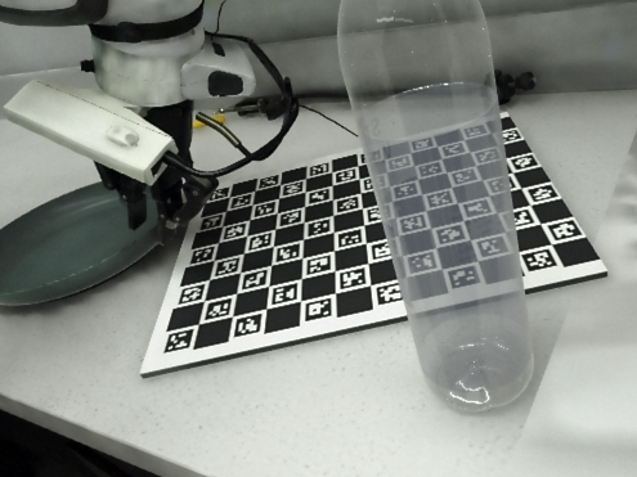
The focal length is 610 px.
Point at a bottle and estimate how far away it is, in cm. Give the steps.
Position in the image: (429, 167)
Endpoints: (372, 186), (505, 153)
Apparent size = sqrt((505 - 372)^2 + (186 - 153)^2) = 137 px
Real size: about 6.9 cm
Depth = focal length * real size / apparent size = 610 * 6.9 / 137 = 30.7 cm
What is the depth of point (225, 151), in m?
0.90
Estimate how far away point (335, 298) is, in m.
0.50
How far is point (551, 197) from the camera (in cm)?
54.4
